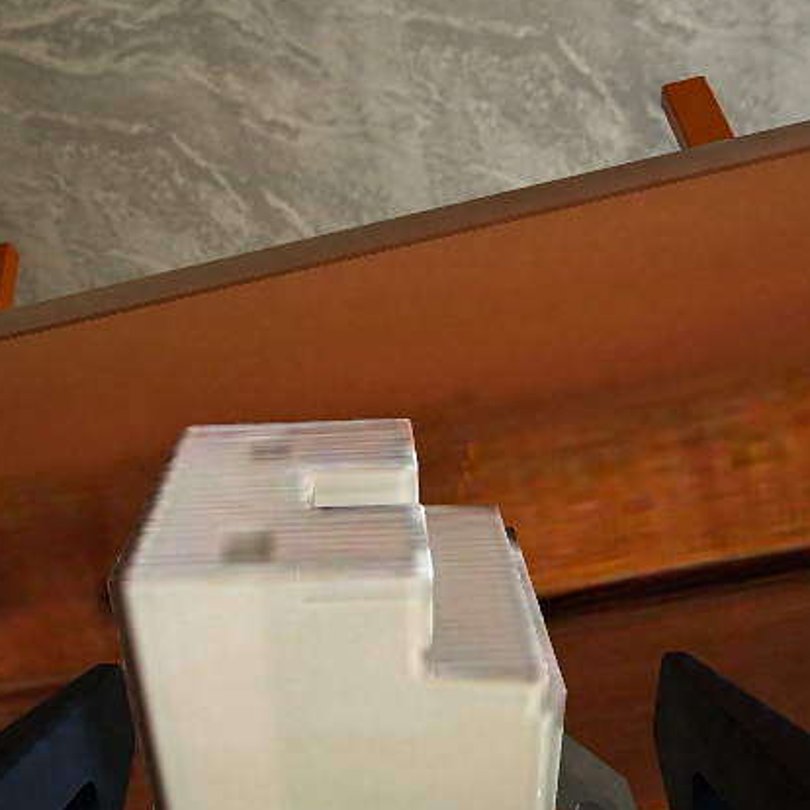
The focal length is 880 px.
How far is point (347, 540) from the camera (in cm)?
9.3
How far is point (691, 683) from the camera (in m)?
0.100
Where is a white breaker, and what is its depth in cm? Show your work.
Location: (272, 672)
Edges: (133, 714), (547, 630)
Span in pixels = √((547 - 133)² + (714 - 630)²) = 422 px
True span ≈ 4.7 cm
Distance from the camera = focal length · true span / span in pixels = 880 · 4.7 / 422 = 9.8 cm
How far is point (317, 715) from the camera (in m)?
0.096
